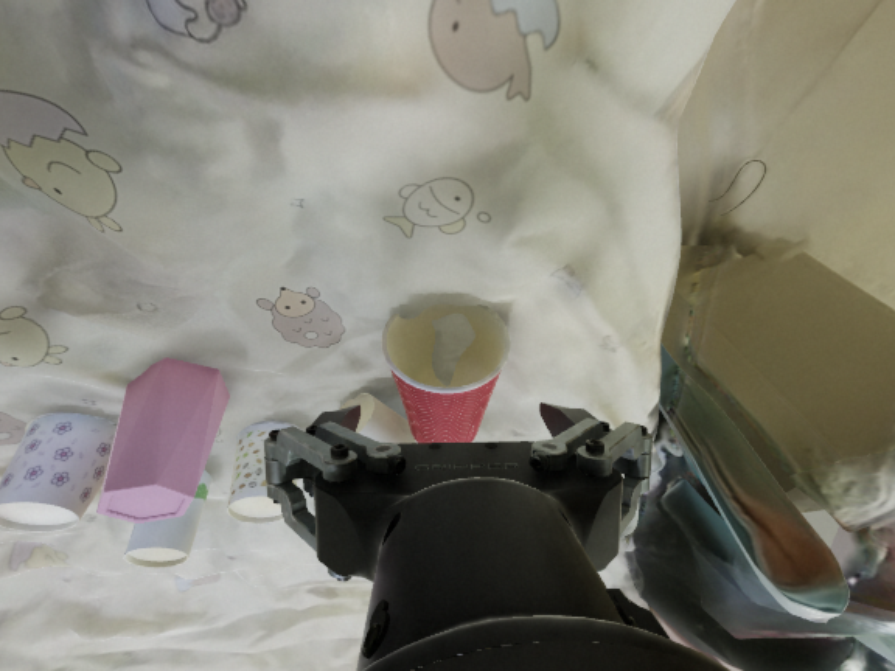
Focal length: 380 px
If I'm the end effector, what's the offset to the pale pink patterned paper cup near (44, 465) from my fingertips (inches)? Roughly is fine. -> Left 12 in, down 2 in and forward 2 in
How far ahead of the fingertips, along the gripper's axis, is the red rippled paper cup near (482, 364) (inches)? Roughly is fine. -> About 3 in
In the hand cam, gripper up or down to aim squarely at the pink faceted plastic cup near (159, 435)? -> Down
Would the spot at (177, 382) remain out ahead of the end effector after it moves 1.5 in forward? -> Yes
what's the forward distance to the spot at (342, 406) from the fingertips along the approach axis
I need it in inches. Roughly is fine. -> About 5 in
